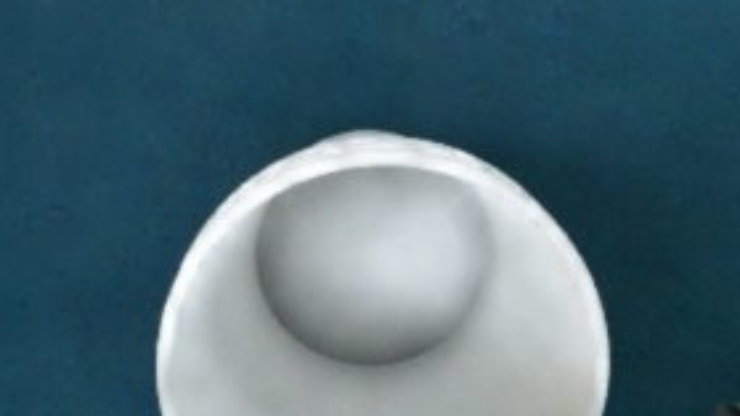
est. distance the surface at (x=375, y=348) to the surface at (x=417, y=303) ... 14 mm
the surface at (x=417, y=303) or the surface at (x=205, y=300) in front ... the surface at (x=205, y=300)
the surface at (x=279, y=231) observed depth ... 256 mm
camera-to-surface at (x=375, y=348) distance ... 262 mm
more distant of the surface at (x=425, y=155) / the surface at (x=494, y=308) ... the surface at (x=494, y=308)
measured distance the surface at (x=425, y=155) to the surface at (x=404, y=337) ... 93 mm
the surface at (x=404, y=337) camera range ... 262 mm
